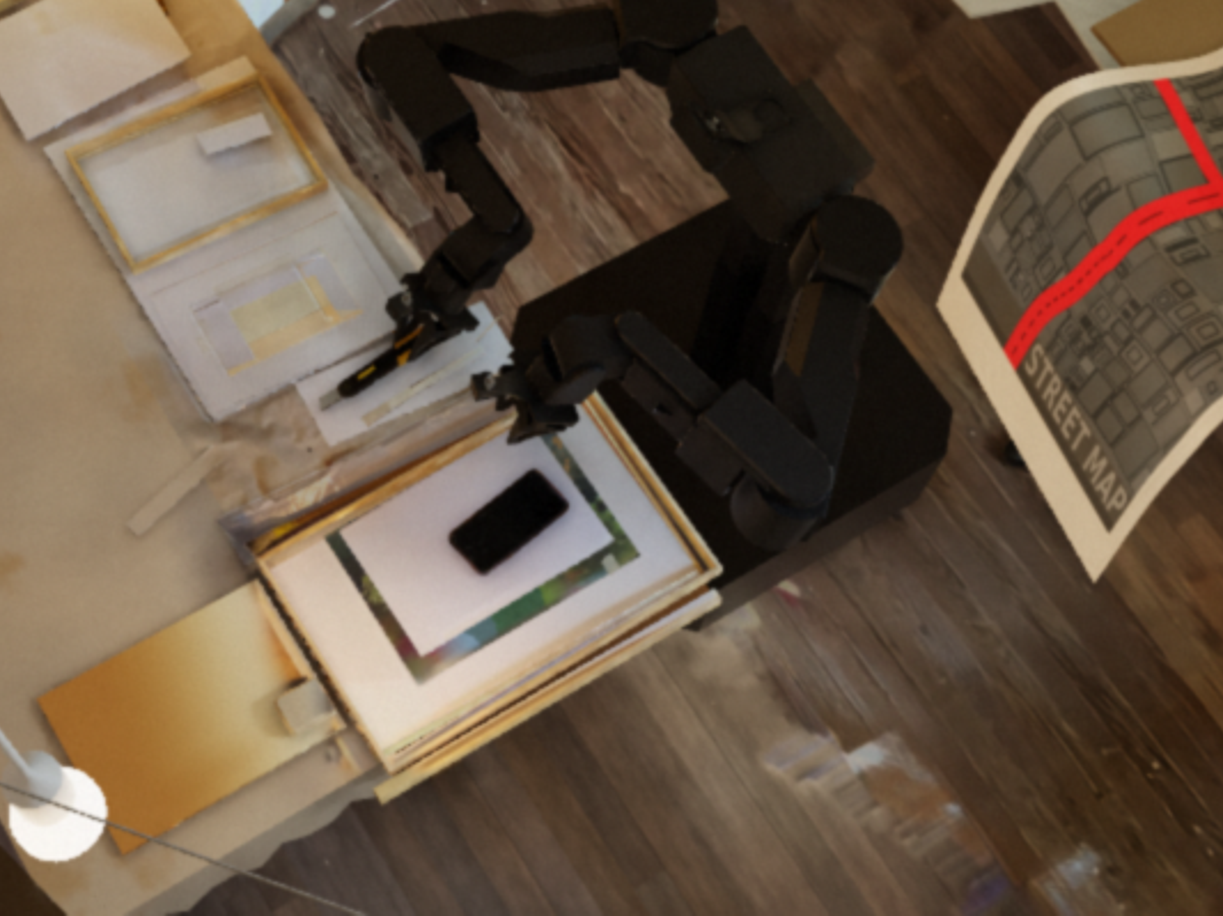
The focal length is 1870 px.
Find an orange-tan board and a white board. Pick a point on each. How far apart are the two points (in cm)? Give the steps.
Orange-tan board: at (161, 767), depth ≈ 222.8 cm
White board: at (336, 428), depth ≈ 243.9 cm
Offset across the image ≈ 44.2 cm
Depth offset = 243.9 - 222.8 = 21.1 cm
Total distance = √(offset across the image² + depth offset²) = √(44.2² + 21.1²) = 49.0 cm
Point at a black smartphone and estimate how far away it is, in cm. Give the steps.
Location: (533, 506)
Edge pixels: (463, 558), (553, 486)
Size in pixels = √((553 - 463)² + (558 - 486)²) = 115 px
Actual size ≈ 14.9 cm
Distance = focal length × actual size / size in pixels = 1870 × 14.9 / 115 = 242.3 cm
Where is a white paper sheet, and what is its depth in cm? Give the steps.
Location: (395, 552)
Edge pixels: (380, 592), (571, 478)
Size in pixels = √((571 - 380)² + (592 - 478)²) = 222 px
Actual size ≈ 28.5 cm
Distance = focal length × actual size / size in pixels = 1870 × 28.5 / 222 = 240.1 cm
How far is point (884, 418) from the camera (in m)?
3.208
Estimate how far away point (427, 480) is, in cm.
240.3
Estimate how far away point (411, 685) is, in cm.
229.4
